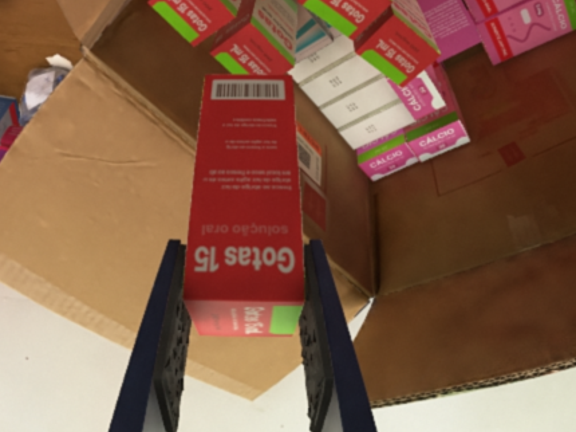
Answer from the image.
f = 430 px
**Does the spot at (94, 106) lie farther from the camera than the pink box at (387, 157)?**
No.

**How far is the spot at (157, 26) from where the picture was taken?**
9.9 in.

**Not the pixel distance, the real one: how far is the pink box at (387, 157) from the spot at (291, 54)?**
8.3 in.

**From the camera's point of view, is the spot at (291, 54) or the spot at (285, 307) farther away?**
The spot at (291, 54).

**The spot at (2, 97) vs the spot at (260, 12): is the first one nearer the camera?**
No.

